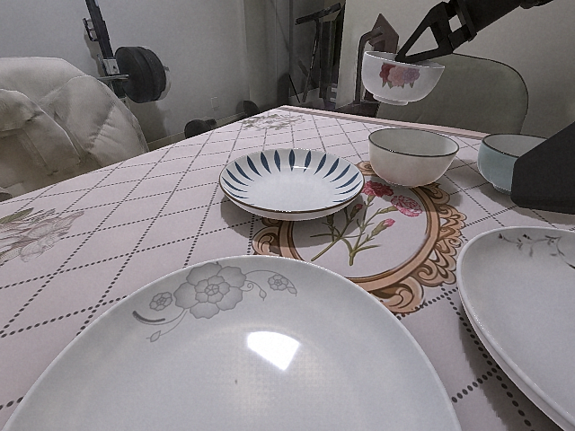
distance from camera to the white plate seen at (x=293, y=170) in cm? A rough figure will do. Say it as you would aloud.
Forty-two centimetres.
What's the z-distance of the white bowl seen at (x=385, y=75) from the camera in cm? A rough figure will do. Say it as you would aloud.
Thirty-eight centimetres.
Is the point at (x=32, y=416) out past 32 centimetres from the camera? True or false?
False.
